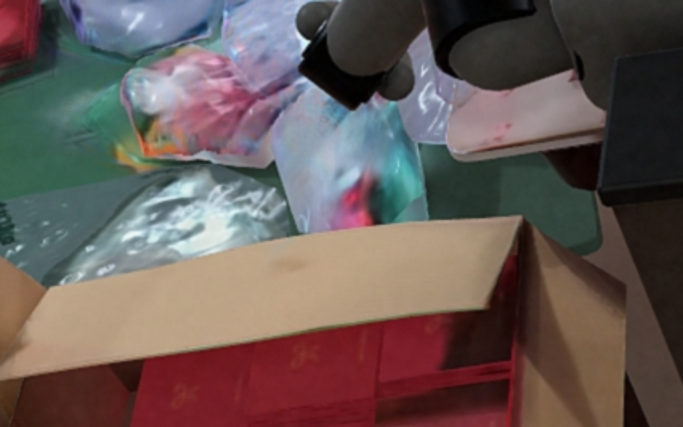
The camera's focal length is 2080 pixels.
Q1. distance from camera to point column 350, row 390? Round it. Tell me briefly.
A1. That's 2.2 meters.

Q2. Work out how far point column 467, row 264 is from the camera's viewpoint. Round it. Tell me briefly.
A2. Its depth is about 2.1 meters.

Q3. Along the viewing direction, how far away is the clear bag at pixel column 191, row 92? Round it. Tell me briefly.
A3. Roughly 2.6 meters.

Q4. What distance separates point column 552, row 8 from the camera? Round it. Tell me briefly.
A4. Somewhere near 1.5 meters.

